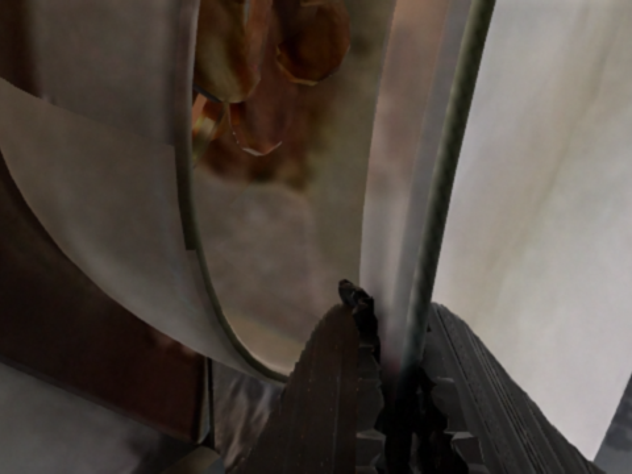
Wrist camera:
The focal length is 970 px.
In this photo, of the spot at pixel 624,273 and the spot at pixel 464,456, the one closer to the camera is the spot at pixel 464,456.
In this photo, of the spot at pixel 44,216 and the spot at pixel 583,419, the one closer to the camera is the spot at pixel 44,216.
In this photo, of the spot at pixel 630,191 and the spot at pixel 194,362, the one closer to the camera is the spot at pixel 630,191.
Measured from the camera, the spot at pixel 370,90 is 10 inches away.
The spot at pixel 194,362 and the spot at pixel 464,456 sit about 9 inches from each other.
Straight-line distance, the spot at pixel 370,90 to the spot at pixel 583,419: 4 inches.
